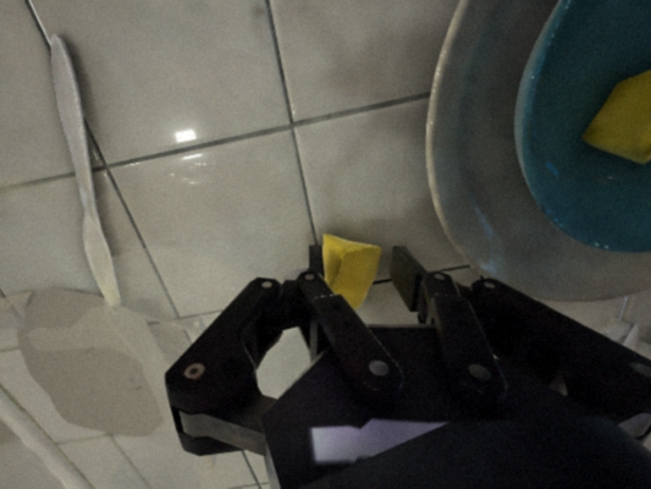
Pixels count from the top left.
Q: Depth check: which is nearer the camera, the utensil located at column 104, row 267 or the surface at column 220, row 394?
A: the surface at column 220, row 394
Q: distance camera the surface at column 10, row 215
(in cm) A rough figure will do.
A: 16 cm
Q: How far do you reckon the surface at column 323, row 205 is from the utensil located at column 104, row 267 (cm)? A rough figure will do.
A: 15 cm
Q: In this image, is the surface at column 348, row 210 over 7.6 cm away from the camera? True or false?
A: true
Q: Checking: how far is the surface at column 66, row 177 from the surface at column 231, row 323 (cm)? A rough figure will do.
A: 15 cm
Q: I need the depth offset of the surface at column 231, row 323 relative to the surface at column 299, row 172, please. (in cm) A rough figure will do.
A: -7 cm
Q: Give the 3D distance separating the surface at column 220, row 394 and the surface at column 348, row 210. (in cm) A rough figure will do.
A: 13 cm
